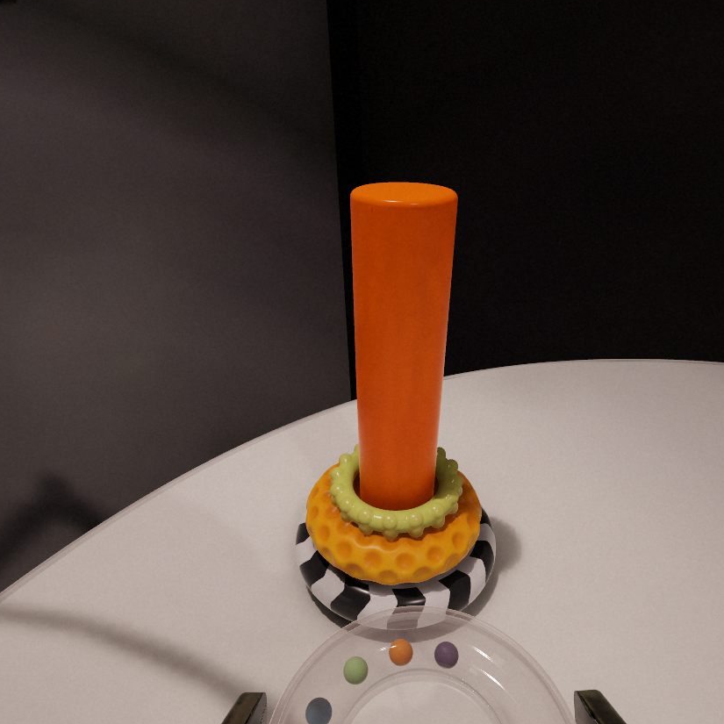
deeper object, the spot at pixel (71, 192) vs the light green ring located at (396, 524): the spot at pixel (71, 192)
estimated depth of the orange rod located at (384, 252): 7.4 inches
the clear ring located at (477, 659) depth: 5.6 inches
